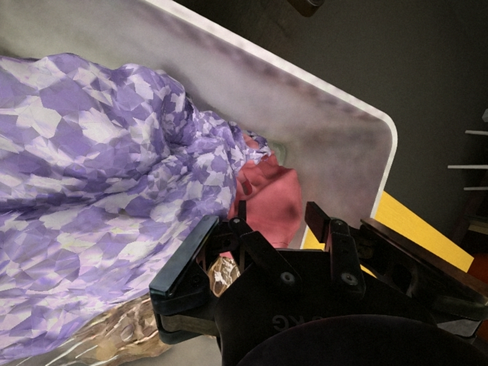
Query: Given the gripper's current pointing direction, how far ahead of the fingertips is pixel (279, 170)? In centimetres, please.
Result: 7.7cm
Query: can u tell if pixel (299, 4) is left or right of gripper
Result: Right
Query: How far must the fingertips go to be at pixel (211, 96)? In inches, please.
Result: 5.0in
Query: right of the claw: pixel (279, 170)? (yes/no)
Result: Yes
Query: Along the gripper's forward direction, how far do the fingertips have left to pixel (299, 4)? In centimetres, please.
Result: 8.6cm
